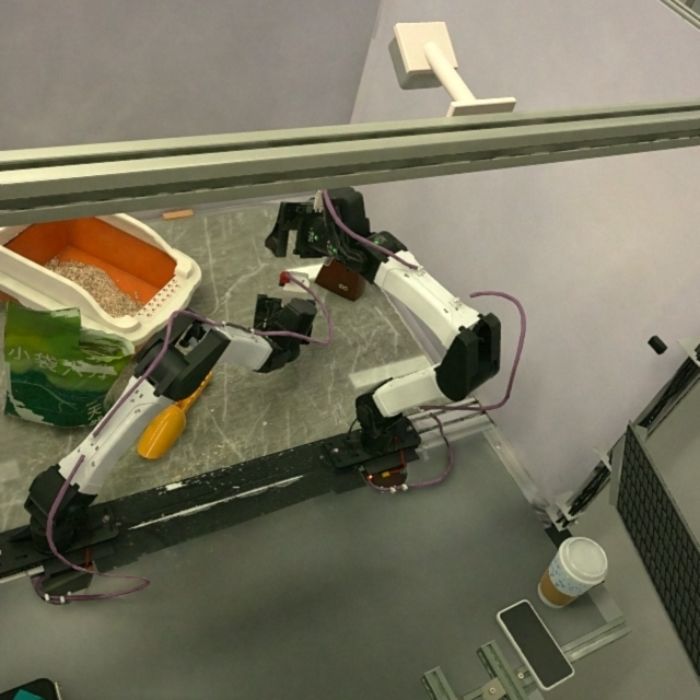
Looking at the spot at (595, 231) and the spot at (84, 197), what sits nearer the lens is the spot at (84, 197).
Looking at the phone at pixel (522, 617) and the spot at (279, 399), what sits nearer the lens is the phone at pixel (522, 617).
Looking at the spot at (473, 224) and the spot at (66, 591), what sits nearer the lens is the spot at (66, 591).
